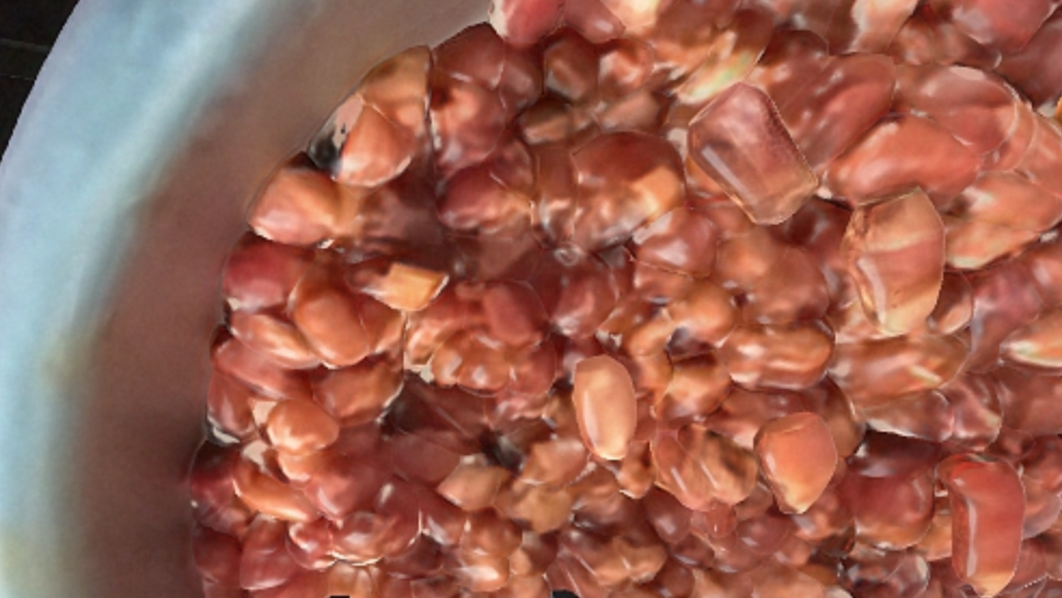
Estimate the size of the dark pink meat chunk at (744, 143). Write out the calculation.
True span ≈ 3.5 cm
Opposite edges: (708, 105), (802, 202)
Apparent span = √((802 − 708)² + (202 − 105)²) = 135 px
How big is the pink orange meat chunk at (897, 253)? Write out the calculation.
True span ≈ 3.6 cm
Opposite edges: (873, 196), (925, 319)
Apparent span = √((925 − 873)² + (319 − 196)²) = 134 px
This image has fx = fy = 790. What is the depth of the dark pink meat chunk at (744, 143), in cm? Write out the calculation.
Depth = focal length × true span / apparent span = 790 × 3.5 / 135 = 20.5 cm
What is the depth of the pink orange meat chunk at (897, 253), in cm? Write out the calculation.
Depth = focal length × true span / apparent span = 790 × 3.6 / 134 = 21.2 cm
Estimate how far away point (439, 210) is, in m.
0.230
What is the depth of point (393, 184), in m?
0.224
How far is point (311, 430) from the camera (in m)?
0.236
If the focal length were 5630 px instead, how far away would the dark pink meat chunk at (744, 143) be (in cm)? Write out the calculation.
Depth = focal length × true span / apparent span = 5630 × 3.5 / 135 = 146.0 cm
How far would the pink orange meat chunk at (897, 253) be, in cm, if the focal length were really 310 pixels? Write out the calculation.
Depth = focal length × true span / apparent span = 310 × 3.6 / 134 = 8.3 cm
